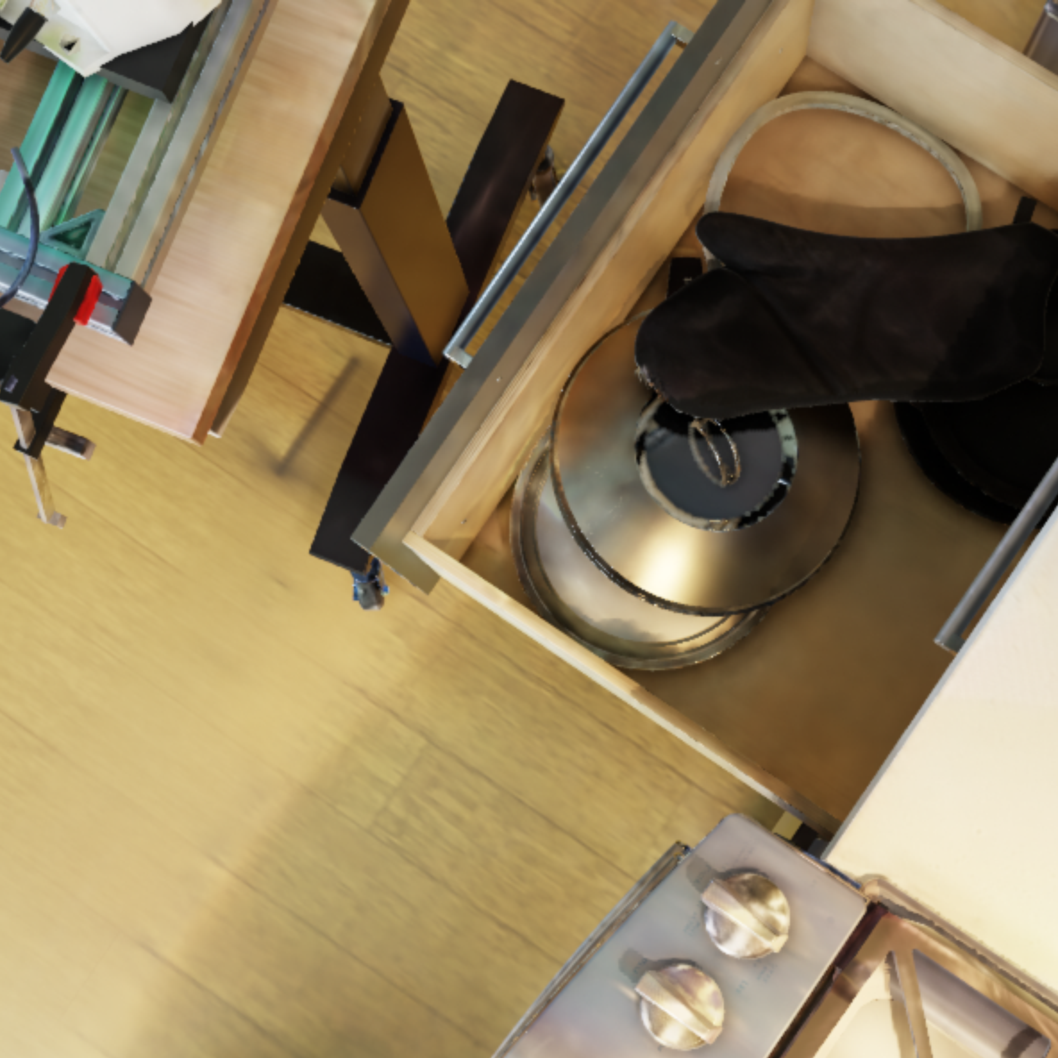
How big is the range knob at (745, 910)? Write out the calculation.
Real size ≈ 5.3 cm
Edge pixels: (739, 874), (755, 958)
Size in pixels = √((755 - 739)² + (958 - 874)²) = 86 px
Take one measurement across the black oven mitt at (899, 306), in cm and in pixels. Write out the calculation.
Real size ≈ 36.2 cm
Edge pixels: (645, 318), (1046, 300)
Size in pixels = √((1046 - 645)² + (318 - 300)²) = 401 px
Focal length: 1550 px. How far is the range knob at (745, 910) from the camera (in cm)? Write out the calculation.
Distance from the camera = focal length · real size / size in pixels = 1550 · 5.3 / 86 = 95.5 cm
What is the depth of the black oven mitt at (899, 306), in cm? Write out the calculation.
Distance from the camera = focal length · real size / size in pixels = 1550 · 36.2 / 401 = 139.9 cm
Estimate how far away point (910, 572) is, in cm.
144.3
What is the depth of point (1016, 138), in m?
1.381
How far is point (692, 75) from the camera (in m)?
1.221
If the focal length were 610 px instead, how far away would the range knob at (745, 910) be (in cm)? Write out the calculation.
Distance from the camera = focal length · real size / size in pixels = 610 · 5.3 / 86 = 37.6 cm
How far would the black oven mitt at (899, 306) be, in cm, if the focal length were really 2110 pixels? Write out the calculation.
Distance from the camera = focal length · real size / size in pixels = 2110 · 36.2 / 401 = 190.5 cm
